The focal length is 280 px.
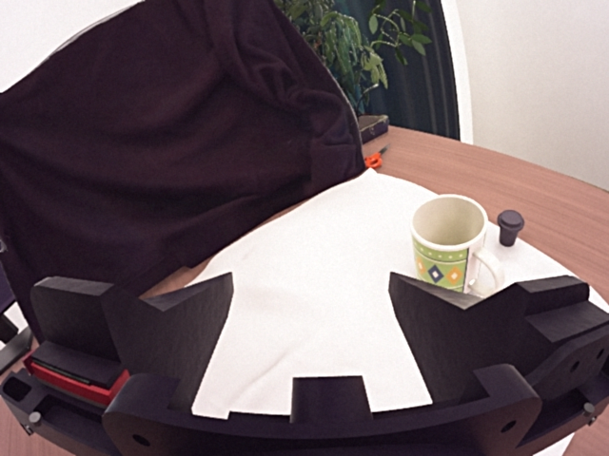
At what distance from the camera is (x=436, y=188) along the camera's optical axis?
44.3cm

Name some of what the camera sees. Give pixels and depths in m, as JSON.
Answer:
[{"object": "coffee cup", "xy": [452, 256], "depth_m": 0.231}, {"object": "small dark container", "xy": [507, 239], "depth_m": 0.286}]

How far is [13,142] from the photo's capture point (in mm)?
241

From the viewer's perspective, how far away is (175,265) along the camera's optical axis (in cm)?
47.3

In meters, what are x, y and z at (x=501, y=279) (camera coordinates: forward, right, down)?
(0.209, 0.177, 0.047)

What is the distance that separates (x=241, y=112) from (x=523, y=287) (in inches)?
18.57

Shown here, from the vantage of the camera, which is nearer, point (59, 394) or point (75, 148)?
point (59, 394)

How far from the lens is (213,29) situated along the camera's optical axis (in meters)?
0.358

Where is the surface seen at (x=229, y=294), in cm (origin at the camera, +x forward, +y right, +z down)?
(11.9, -3.3, 2.9)

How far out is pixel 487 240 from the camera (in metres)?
0.316

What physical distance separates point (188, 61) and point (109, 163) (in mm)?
198

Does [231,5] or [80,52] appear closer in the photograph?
[80,52]

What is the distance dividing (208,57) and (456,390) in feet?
1.592

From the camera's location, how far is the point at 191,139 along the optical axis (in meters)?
0.413

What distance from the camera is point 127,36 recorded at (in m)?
0.291

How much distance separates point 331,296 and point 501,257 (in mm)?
218

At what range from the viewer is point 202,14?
339 millimetres
